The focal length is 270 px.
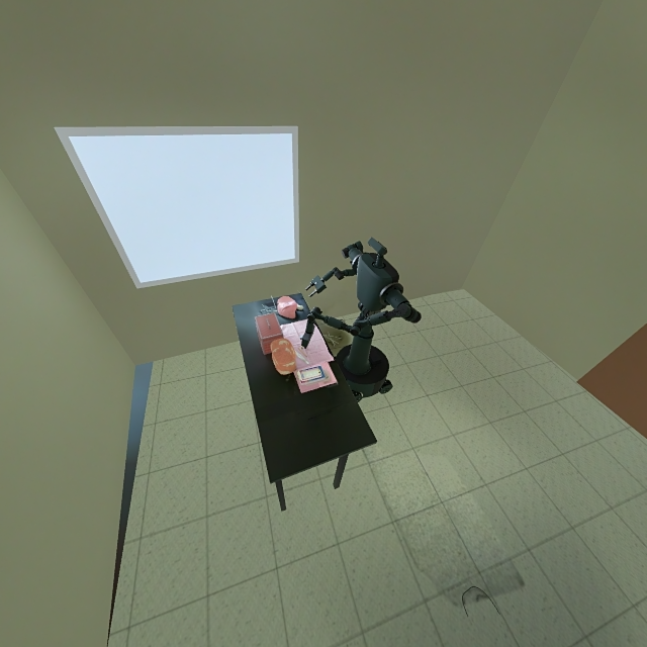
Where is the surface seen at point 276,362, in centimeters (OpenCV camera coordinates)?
(-29.9, 24.8, 173.9)

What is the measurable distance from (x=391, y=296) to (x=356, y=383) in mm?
963

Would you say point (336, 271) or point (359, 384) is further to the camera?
point (359, 384)

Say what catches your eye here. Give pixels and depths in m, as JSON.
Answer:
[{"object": "red case", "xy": [269, 330], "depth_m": 1.852}, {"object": "orange bear bag", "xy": [286, 349], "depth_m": 1.915}]

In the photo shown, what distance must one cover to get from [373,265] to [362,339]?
24.42 inches

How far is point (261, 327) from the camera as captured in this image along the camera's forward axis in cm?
186.9

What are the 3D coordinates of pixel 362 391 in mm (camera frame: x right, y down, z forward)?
(340, 596, 2389)

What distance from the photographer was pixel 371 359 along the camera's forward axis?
247.7cm

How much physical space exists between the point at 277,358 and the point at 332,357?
377 mm

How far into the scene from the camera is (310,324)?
1761 millimetres

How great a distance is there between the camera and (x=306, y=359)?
6.191 ft

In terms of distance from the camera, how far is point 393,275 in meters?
1.68

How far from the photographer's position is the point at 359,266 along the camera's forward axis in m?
1.84

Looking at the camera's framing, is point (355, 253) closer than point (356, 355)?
Yes

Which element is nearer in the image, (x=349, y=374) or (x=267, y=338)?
(x=267, y=338)

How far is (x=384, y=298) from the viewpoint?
1684 millimetres

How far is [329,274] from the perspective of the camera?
7.148 feet

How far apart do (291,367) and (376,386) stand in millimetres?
958
